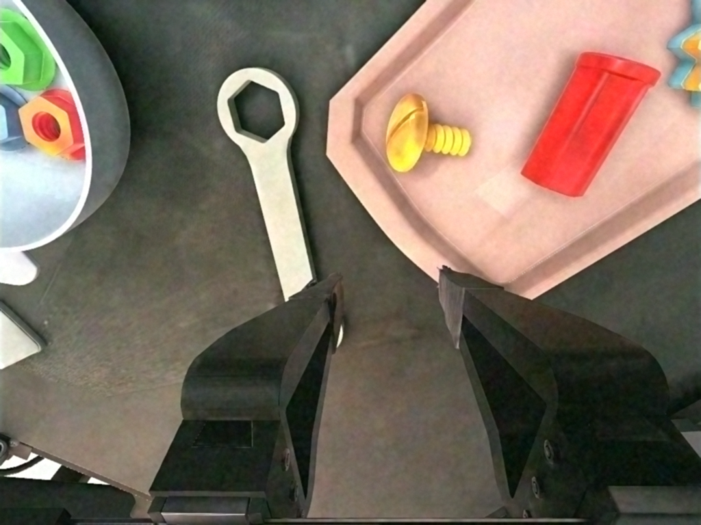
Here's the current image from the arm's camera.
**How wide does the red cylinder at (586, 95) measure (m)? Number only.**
0.028

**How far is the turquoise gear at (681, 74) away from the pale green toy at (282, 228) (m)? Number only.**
0.190

